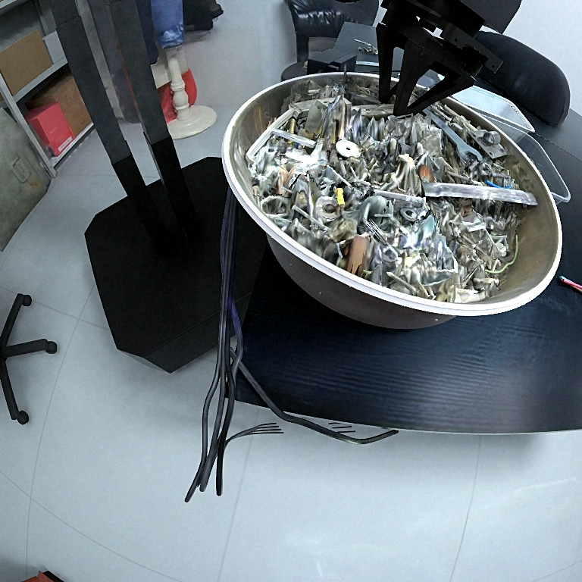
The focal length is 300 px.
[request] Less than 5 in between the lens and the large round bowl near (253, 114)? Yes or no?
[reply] No.
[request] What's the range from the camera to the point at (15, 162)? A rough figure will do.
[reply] 41 in.
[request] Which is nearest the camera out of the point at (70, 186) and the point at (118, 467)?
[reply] The point at (118, 467).
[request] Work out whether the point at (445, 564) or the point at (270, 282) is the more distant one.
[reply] The point at (445, 564).
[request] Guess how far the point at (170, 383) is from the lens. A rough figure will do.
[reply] 35 in.
